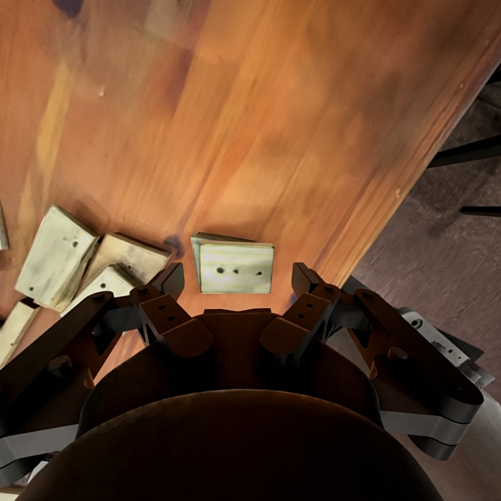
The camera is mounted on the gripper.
Pointing the TCP at point x=73, y=8 means moving it in the image up.
The small pale wooden block at x=214, y=260 appears at a camera distance of 162 mm.
Measured from the fingertips, point x=374, y=122 is 178 mm away.
The gripper-frame move from the fingertips to point x=158, y=215 is 77 mm to the left, 39 mm up and 46 mm forward.
Viewed through the wrist-mounted camera, the small pale wooden block at x=214, y=260 is displaced vertically from the gripper's boresight by 5 mm up.
The distance from the camera to point x=73, y=8 comes out to 133 mm.
